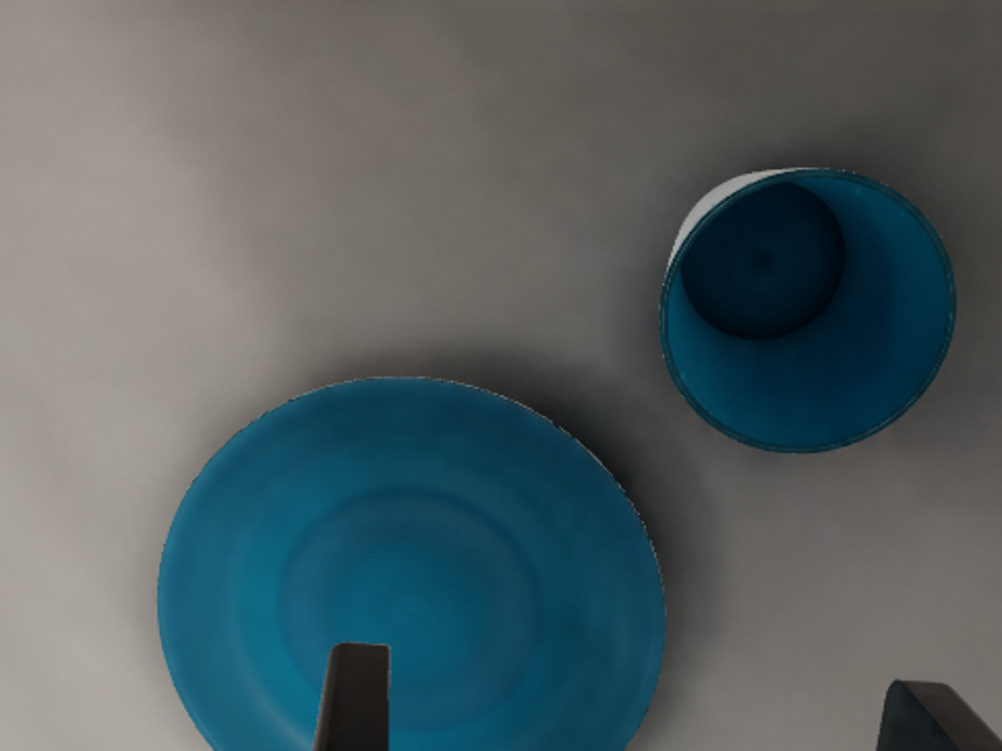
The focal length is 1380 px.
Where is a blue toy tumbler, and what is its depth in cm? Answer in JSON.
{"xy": [787, 323], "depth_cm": 24.6}
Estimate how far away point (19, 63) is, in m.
0.253
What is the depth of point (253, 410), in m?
0.268
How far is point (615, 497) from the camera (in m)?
0.254
